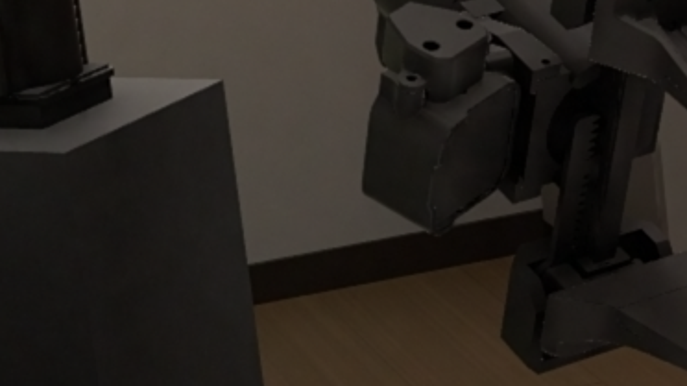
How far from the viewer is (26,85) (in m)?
1.532

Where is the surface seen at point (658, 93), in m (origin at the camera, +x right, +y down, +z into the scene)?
(0.109, -0.035, 1.073)

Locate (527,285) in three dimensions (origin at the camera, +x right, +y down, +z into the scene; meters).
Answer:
(0.065, 0.033, 1.091)

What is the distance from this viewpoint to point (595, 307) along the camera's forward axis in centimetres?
107.8

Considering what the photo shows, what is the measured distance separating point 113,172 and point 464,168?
0.477m

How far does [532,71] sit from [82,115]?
53.3cm

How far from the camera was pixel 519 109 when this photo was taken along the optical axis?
106.9 centimetres

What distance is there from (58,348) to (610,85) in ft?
1.702

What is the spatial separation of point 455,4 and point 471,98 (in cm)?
6.8

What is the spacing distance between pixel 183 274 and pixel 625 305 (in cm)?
51.8

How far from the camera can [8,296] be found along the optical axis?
1516mm

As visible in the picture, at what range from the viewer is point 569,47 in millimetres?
1066

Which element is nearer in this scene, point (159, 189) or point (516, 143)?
point (516, 143)

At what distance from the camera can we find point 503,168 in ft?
3.540

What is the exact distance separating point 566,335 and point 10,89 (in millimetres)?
511

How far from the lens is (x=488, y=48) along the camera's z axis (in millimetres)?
1055

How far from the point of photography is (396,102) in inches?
40.76

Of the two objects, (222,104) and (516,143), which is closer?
(516,143)

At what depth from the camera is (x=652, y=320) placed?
1.068m

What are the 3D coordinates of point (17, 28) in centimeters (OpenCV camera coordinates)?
(-16.1, -8.1, 152.5)
